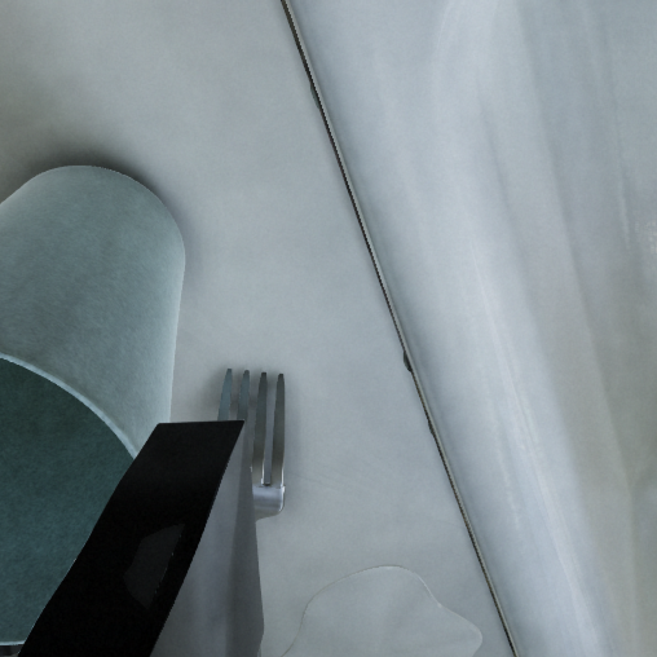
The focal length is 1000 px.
How far must the jaws travel forward to reach the level of the silver fork @ (268, 501) (centimeters)? Just the number. -> 24.4
How far are the fingers' ends from pixel (530, 366) (centimeters)? Just the number. -> 25.9
How far does pixel (530, 243) sit from the gripper fingertips (centimeters)? Just the number. -> 27.4
What's the left-right separation from the fingertips to the silver fork @ (268, 501) (centimeters)? -> left 5.8
